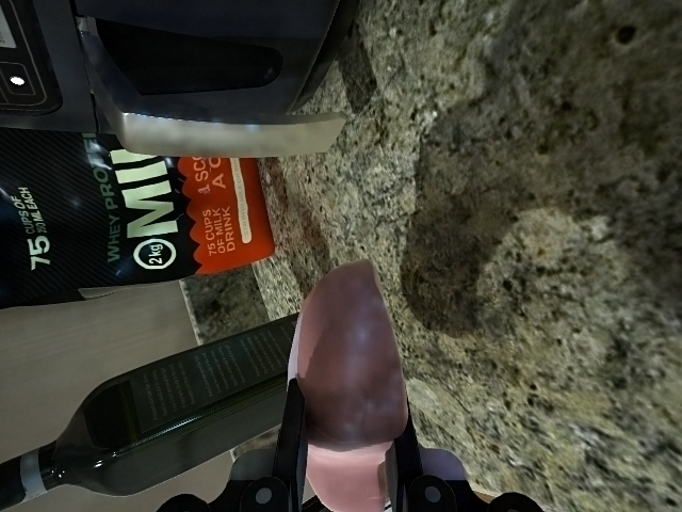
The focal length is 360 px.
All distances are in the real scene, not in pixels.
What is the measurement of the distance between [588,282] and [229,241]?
14.66 inches

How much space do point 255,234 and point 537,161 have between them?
351 millimetres

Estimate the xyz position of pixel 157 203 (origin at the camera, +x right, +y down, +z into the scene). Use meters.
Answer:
(-0.206, -0.059, 0.406)

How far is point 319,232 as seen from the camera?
36.9 cm

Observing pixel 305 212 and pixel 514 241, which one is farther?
pixel 305 212

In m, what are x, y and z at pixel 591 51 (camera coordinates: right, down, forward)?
(0.101, -0.082, 0.146)

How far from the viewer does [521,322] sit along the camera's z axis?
20.0 centimetres

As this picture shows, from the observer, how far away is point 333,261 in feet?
1.18

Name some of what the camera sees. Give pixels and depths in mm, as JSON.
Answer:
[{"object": "pink packet", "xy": [362, 360], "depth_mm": 112}, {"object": "dark green bottle", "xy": [143, 418], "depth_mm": 259}]

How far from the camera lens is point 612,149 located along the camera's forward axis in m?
0.15

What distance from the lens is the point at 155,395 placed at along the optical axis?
27.3 cm

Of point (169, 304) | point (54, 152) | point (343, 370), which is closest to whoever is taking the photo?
point (343, 370)

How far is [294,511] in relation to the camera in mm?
105

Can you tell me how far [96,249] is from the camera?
15.08 inches

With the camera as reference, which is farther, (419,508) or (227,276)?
(227,276)

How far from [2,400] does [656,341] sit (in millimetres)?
600

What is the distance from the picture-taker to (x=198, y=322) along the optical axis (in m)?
0.52

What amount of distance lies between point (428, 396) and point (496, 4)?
25.4 centimetres
